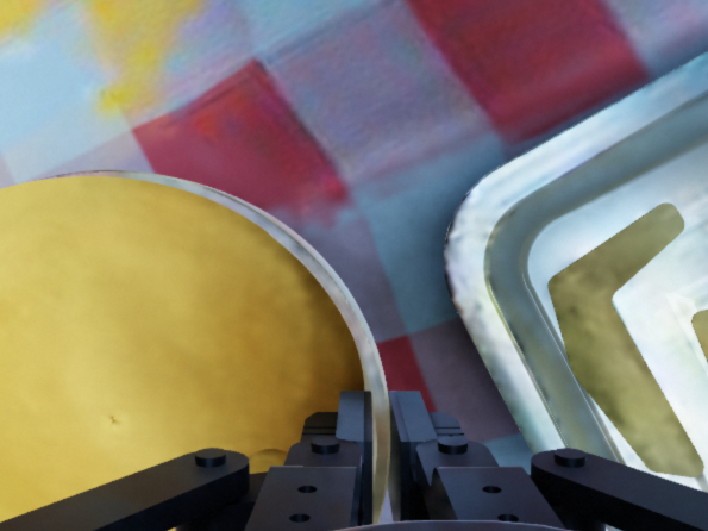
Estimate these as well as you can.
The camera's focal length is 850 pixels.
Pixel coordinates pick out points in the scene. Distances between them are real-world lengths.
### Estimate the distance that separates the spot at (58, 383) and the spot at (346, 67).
4.4 inches

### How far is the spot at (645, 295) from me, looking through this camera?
8.8 inches

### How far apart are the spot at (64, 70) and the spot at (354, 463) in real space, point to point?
6.5 inches

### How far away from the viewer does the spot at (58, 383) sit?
7.2 inches

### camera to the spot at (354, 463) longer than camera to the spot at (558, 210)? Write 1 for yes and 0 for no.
0

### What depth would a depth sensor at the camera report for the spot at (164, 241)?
6.7 inches

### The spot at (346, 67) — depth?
9.1 inches

